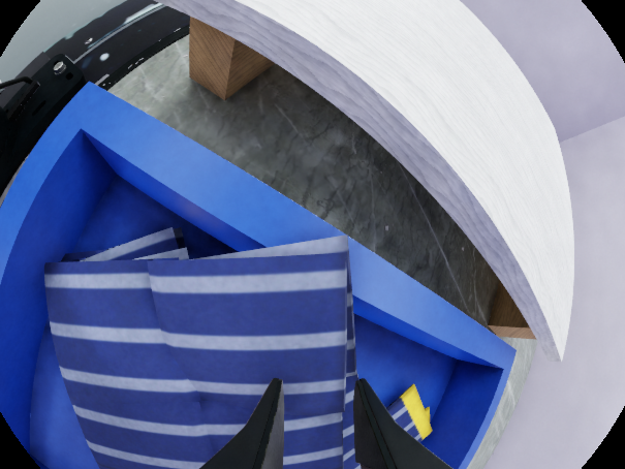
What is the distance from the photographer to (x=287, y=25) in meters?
0.069

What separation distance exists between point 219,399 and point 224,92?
189 mm

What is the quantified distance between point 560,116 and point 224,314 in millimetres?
952

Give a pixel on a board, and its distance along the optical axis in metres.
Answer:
(494, 155), 0.109 metres

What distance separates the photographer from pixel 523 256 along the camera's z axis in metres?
0.106

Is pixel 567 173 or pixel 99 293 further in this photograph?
pixel 567 173

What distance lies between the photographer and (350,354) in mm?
111

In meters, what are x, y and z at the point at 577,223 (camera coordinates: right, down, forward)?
(0.638, -0.026, 0.343)

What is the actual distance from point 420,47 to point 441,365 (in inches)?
10.04

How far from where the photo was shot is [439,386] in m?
0.186

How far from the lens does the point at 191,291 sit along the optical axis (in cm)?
8.7

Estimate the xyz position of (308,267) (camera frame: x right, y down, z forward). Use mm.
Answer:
(-2, 12, 90)

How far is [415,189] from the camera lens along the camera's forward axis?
21.3 cm

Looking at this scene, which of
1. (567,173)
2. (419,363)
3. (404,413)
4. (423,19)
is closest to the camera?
(423,19)

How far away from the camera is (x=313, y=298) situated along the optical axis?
91 mm

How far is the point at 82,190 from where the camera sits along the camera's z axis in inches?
3.53

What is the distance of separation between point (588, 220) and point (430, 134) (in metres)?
0.647
